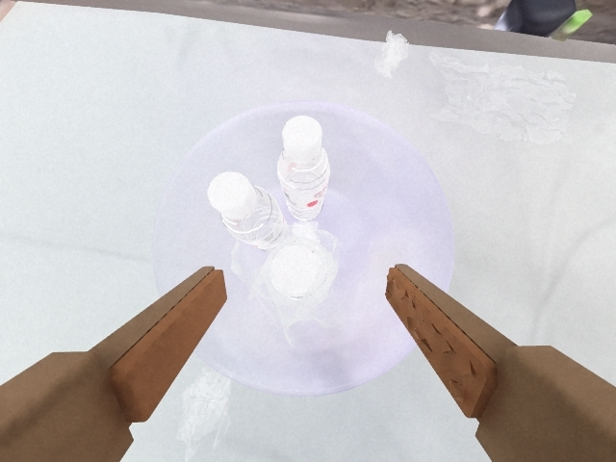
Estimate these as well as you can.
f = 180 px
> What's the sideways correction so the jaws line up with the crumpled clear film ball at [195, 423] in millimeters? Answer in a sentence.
For the fingers to line up with the crumpled clear film ball at [195, 423], the hand should shift 127 mm left.
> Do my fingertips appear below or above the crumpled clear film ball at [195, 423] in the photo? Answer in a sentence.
In the photo, the fingertips are above the crumpled clear film ball at [195, 423].
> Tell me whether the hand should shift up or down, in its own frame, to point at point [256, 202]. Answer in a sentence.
To aim directly at point [256, 202], the end effector must shift, in its own frame, up.
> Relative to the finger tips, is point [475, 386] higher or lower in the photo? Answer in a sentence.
Point [475, 386] is lower in the photo.
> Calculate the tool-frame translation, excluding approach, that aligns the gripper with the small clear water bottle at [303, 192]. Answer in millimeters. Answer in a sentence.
In the gripper's frame, pointing the fingers straight at the small clear water bottle at [303, 192] calls for a shift of 2 mm left and 22 mm up.
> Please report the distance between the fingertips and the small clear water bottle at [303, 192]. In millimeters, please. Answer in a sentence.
Measured at the fingertips, my distance to the small clear water bottle at [303, 192] is 144 mm.
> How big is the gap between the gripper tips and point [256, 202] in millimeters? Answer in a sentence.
The gap from the gripper tips to point [256, 202] is around 107 mm.
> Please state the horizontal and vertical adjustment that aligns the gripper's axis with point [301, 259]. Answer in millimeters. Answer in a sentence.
In gripper coordinates, pointing the fingers straight at point [301, 259] calls for a shift of 3 mm left and 18 mm down.
